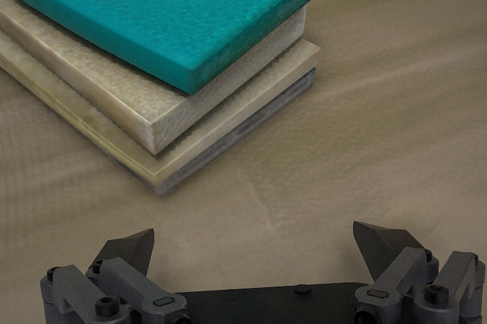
fingertip line-up move for point (48, 251) (cm; use signs: + is right and down): -11, 3
sideways offset of point (115, 27) from fingertips (cm; count right as positive): -7
end effector lateral offset to point (282, 237) (cm; use signs: + is right): 2
point (48, 251) depth estimate (cm): 27
hand-cam up/down offset from the gripper's centerline to point (115, 27) (cm; use signs: + is down): -9
depth at point (115, 27) (cm): 25
tool tip to point (282, 237) along axis (cm): 4
Cam view up-or-down from the gripper axis for point (282, 237): down
